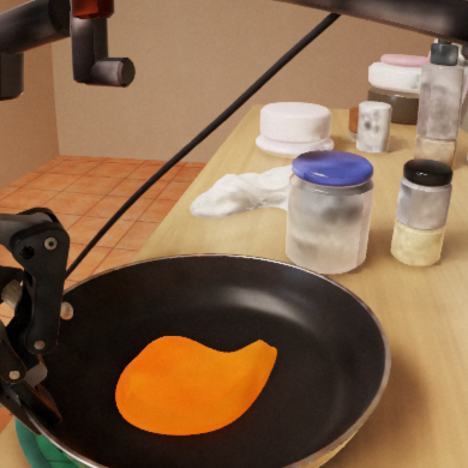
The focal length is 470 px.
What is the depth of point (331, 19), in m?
0.23
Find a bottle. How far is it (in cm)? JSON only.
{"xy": [438, 105], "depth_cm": 68.0}
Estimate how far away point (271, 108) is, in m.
0.80
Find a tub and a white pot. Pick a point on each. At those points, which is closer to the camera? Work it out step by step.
Tub: at (341, 183), depth ≈ 38.9 cm
White pot: at (295, 136), depth ≈ 76.2 cm
Compare the depths: 38.9 < 76.2
Closer to the camera: tub
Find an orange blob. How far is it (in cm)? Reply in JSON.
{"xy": [215, 395], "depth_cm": 22.2}
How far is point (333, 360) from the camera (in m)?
0.27
